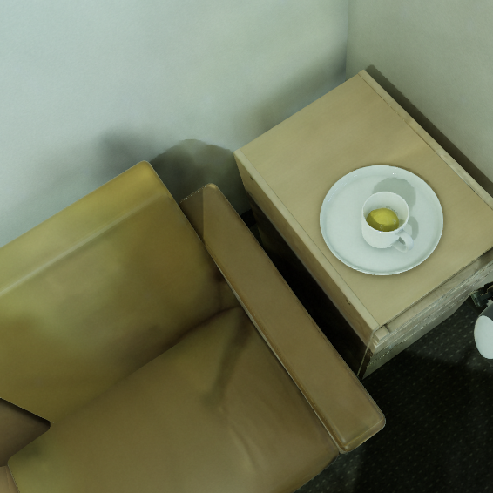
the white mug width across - 88 millimeters
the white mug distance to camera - 997 millimeters
